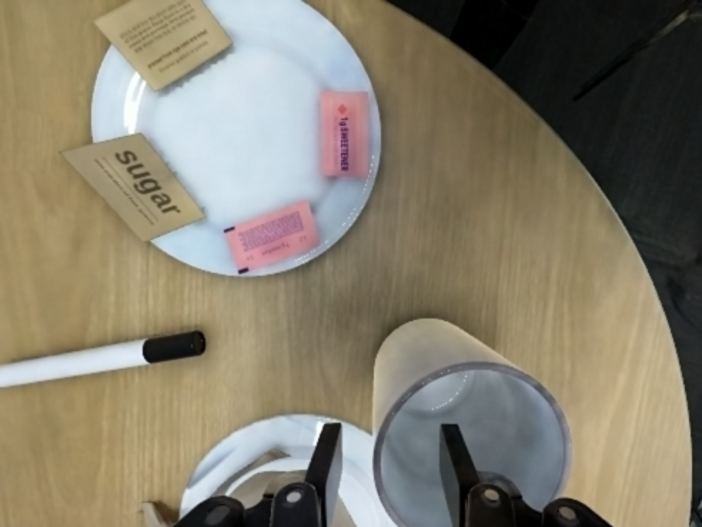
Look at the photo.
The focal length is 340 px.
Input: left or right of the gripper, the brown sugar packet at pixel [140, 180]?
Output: Left.
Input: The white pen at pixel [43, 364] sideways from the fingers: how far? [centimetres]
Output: Left by 23.8 centimetres.
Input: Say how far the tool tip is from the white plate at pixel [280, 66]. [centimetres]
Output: Approximately 24.7 centimetres.
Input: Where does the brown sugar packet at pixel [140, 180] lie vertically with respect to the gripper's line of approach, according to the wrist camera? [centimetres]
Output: Up by 12.2 centimetres.
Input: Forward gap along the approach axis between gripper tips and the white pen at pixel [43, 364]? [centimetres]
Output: Approximately 9.5 centimetres.
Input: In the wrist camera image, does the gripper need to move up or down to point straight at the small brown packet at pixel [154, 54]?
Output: Up.
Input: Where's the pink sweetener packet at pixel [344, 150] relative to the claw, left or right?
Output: Left.
